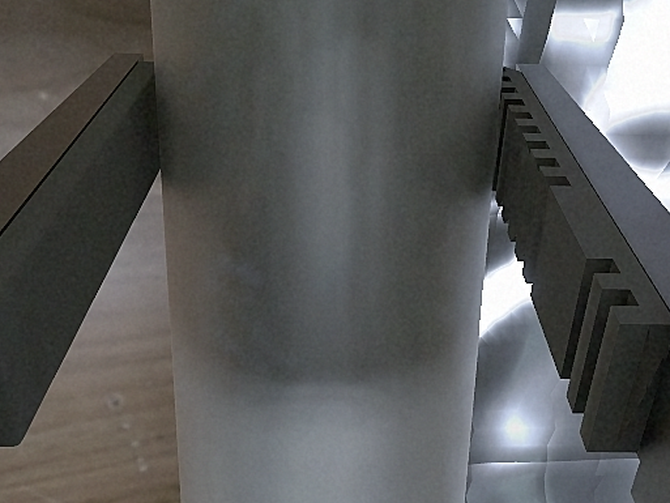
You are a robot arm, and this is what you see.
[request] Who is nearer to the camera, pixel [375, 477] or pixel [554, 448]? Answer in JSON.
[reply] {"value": "pixel [375, 477]"}
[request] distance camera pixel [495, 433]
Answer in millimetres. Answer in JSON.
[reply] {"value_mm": 141}
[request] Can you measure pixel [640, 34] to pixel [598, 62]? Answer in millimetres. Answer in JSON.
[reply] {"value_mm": 8}
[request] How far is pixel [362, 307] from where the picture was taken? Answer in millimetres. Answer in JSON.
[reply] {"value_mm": 79}
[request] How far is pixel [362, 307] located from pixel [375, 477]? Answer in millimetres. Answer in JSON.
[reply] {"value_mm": 22}
